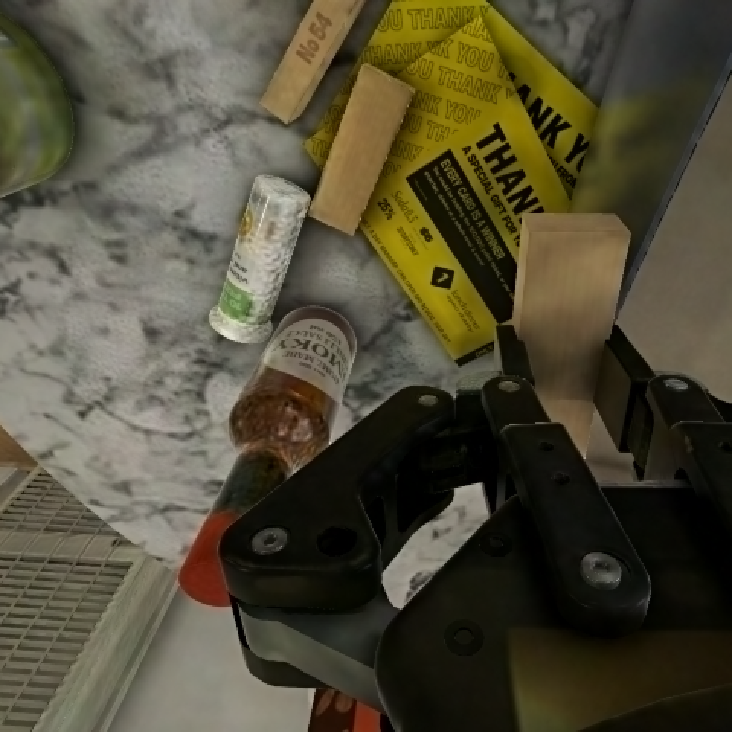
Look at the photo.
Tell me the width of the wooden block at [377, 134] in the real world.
about 26 mm
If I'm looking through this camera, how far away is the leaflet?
about 266 mm
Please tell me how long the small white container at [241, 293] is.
about 80 mm
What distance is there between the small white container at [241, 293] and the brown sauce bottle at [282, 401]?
about 78 mm
